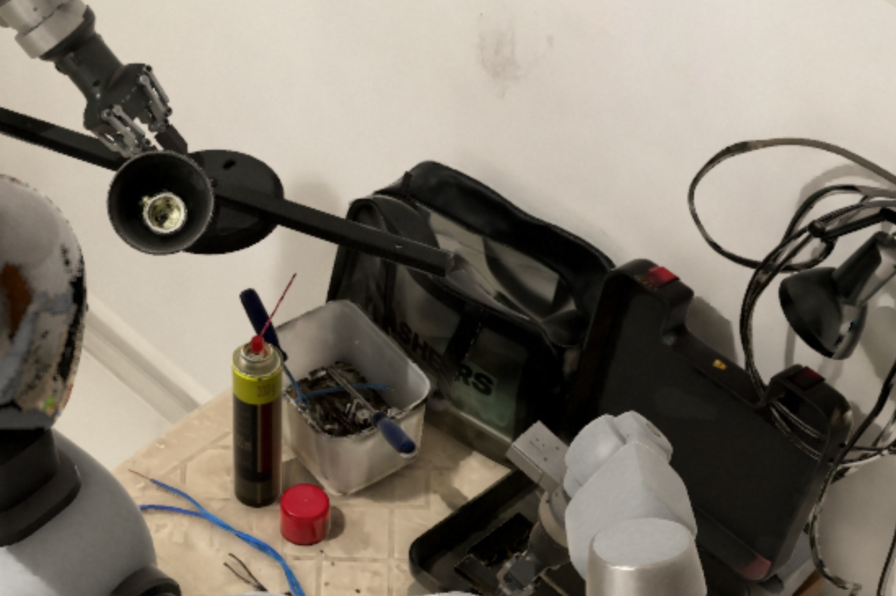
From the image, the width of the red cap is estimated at 0.2 ft.
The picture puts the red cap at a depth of 8.6 ft.
